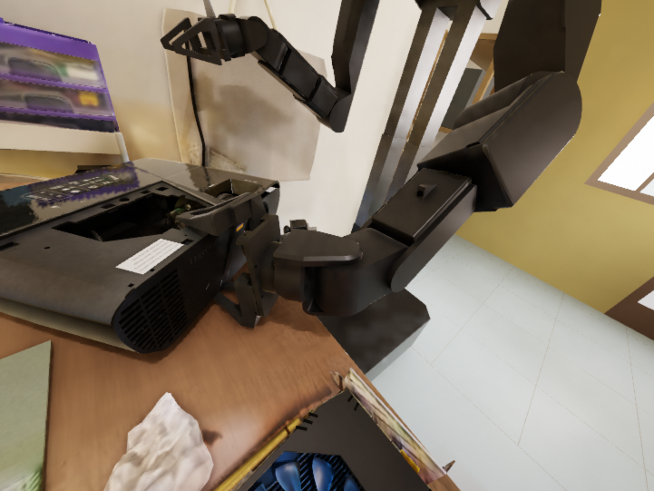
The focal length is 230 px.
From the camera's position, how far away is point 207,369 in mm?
232

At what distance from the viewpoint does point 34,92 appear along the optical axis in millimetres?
436

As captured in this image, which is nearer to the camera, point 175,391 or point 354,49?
point 175,391

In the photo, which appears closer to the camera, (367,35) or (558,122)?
(558,122)

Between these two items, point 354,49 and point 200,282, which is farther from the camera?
point 354,49

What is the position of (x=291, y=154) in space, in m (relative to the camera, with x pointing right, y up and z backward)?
(-0.139, 0.357, -0.919)

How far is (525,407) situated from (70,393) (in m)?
1.558

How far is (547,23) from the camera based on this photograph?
29.3 cm

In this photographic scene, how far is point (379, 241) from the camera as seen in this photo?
0.814ft

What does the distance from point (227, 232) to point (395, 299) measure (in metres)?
0.989

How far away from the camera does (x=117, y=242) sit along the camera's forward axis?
206 mm

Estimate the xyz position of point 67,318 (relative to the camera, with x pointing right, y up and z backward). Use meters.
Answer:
(-0.184, -0.052, -0.163)

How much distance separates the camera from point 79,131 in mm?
492

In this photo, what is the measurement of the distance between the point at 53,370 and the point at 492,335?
1.777 meters

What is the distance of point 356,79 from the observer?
27.81 inches

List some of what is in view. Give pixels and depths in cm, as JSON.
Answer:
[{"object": "crumpled white tissue", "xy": [176, 442], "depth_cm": 17.3}]

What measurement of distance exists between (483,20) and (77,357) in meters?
0.930

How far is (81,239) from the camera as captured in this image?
7.97 inches
